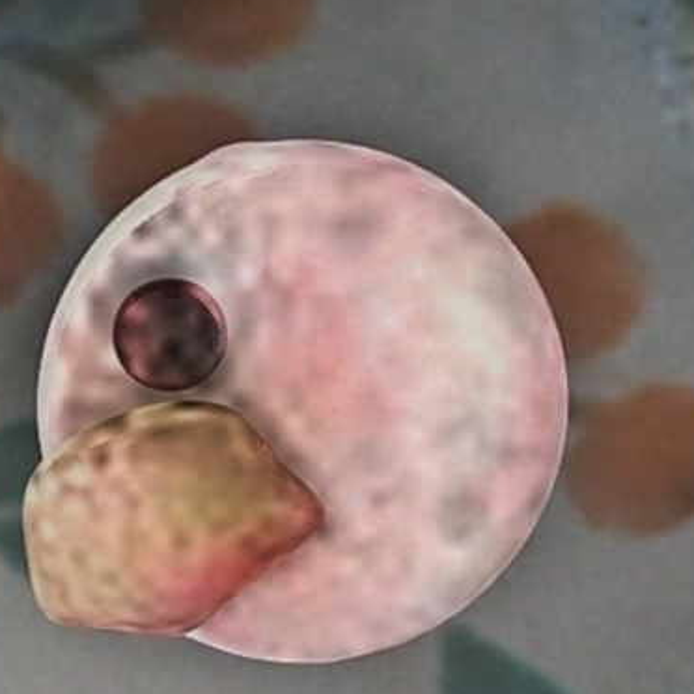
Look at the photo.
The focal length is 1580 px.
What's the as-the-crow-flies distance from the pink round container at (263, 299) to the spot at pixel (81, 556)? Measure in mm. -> 38 millimetres
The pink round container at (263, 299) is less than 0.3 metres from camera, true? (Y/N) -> Y
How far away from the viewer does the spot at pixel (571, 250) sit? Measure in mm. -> 221 millimetres
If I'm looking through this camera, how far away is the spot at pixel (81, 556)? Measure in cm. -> 18.6 centimetres
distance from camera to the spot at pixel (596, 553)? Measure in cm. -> 23.1 centimetres
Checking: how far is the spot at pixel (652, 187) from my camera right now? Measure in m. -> 0.220 metres
